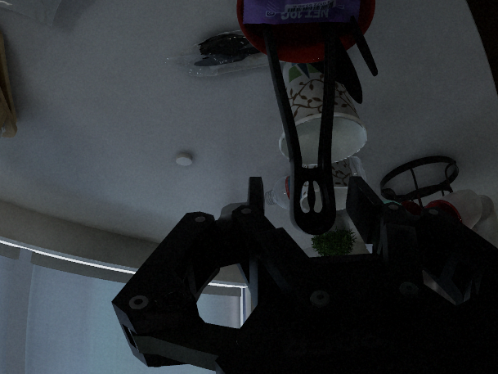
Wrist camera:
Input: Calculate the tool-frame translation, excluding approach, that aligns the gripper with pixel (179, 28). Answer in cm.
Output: It's 10.5cm to the left and 10.6cm up in the gripper's frame.
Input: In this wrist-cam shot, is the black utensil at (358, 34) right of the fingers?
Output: Yes
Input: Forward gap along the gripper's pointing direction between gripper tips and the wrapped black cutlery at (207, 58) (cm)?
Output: Roughly 17.7cm ahead of the tips.
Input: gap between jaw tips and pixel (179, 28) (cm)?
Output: 22.8cm.
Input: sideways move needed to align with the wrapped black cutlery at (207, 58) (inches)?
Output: Maybe 3.0in to the left.
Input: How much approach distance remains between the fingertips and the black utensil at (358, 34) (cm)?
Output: About 2.9cm along the axis.
